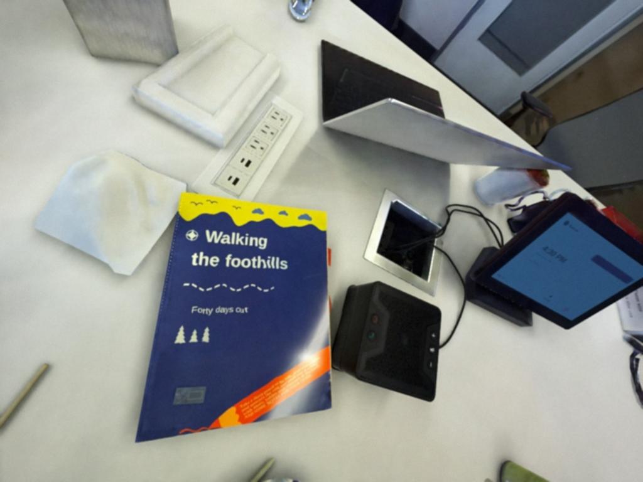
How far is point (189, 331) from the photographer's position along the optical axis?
0.734ft

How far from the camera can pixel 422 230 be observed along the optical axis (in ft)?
1.584

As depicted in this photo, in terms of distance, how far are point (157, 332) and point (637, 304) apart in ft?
3.694

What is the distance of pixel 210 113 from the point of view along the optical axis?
33.1 centimetres

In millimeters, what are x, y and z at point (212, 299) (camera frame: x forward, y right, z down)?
(239, -117, 63)

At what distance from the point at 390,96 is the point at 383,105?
35.4 centimetres

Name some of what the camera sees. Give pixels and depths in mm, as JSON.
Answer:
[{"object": "white rectangular tray", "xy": [199, 103], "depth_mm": 330}, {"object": "tablet", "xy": [576, 280], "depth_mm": 380}, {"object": "laptop", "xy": [388, 119], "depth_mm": 285}, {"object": "white tissue", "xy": [129, 199], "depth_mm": 247}, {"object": "blue book", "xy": [247, 260], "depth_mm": 264}]

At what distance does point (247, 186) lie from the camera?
336 millimetres

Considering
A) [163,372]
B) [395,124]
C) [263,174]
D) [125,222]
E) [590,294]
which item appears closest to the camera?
[163,372]

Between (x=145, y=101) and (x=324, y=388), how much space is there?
1.428ft

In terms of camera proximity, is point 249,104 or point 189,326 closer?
point 189,326

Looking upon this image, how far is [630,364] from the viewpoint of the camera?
585 mm

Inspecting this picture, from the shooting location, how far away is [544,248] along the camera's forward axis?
350 mm

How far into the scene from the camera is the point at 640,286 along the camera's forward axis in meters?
0.384

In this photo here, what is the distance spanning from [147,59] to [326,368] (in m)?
0.500

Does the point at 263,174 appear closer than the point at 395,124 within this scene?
No

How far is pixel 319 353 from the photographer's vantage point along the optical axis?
0.261m

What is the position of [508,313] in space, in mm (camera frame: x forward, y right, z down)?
(440, 370, 144)
